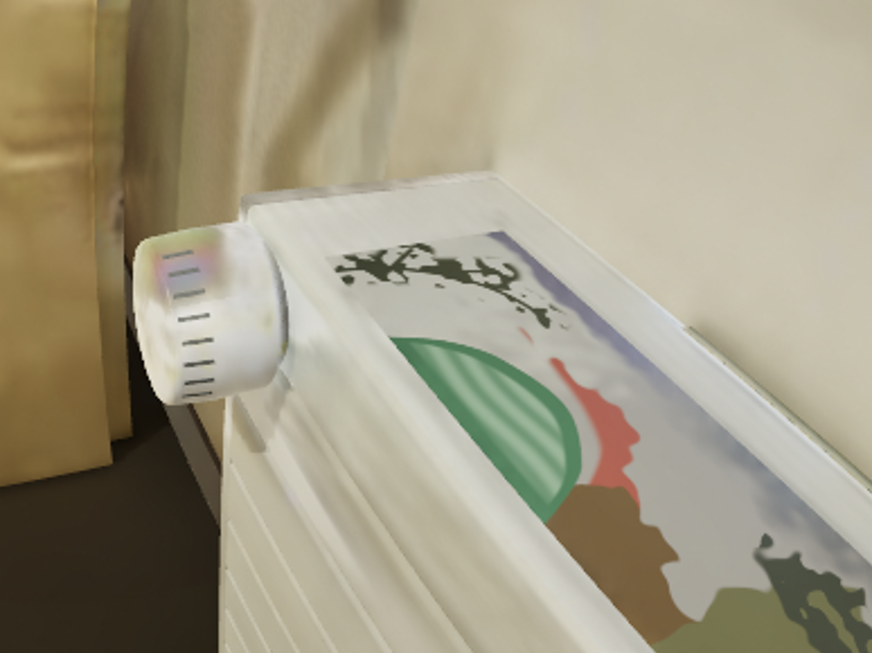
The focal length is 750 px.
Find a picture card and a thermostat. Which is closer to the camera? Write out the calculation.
Picture card: pixel (771, 629), depth ~ 14.6 cm
Thermostat: pixel (210, 318), depth ~ 22.6 cm
Depths: 14.6 < 22.6
Closer: picture card
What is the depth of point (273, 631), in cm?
32.6
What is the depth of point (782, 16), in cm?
21.1
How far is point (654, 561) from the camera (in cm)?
16.1
